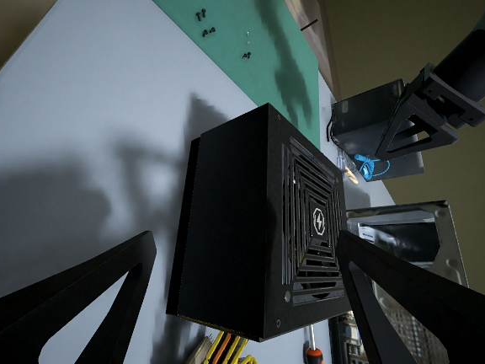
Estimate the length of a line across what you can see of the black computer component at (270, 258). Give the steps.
Actual span ~ 14.1 cm
Edge pixels: (260, 337), (289, 121)
Span in pixels = sqrt((289 - 260)**2 + (337 - 121)**2) = 218 px
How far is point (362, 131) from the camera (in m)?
0.525
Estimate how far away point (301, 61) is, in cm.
47.7
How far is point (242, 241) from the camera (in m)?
0.139
